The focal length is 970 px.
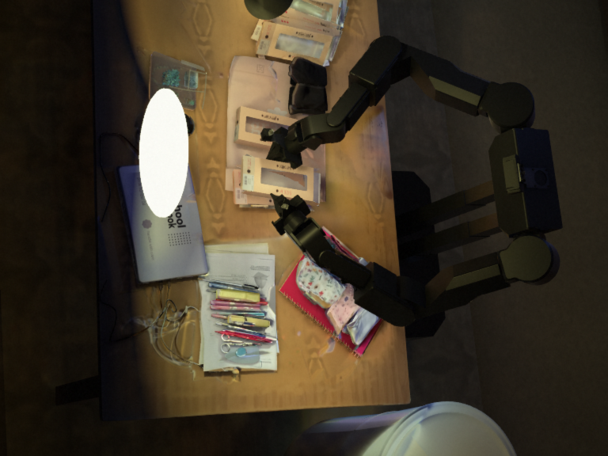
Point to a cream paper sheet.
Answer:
(210,248)

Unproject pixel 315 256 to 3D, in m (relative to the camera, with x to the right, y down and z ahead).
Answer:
(0.029, 0.071, 2.473)

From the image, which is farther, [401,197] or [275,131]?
[401,197]

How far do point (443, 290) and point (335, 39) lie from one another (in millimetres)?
813

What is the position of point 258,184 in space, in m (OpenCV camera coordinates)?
(-0.121, -0.116, 2.575)

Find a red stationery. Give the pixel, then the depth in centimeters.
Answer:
(289,291), 264.2 centimeters

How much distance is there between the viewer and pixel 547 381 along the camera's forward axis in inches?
155.68

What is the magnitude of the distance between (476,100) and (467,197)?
0.397m

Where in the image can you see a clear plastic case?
(177, 80)

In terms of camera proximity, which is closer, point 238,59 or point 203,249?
point 203,249

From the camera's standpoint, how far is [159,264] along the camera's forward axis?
97.13 inches

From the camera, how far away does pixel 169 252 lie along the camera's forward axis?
2.487 m

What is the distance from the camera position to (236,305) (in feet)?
8.385

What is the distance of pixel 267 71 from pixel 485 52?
170.0 cm

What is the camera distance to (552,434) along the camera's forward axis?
12.831ft

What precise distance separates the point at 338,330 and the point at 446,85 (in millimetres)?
706

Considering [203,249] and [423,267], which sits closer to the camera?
[203,249]

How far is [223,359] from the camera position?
8.242 ft

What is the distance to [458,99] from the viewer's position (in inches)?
99.93

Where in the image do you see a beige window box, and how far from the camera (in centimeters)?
[305,43], 276.1 centimeters

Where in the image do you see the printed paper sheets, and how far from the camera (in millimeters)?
(261, 276), 2618 millimeters

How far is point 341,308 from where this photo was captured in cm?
260.8
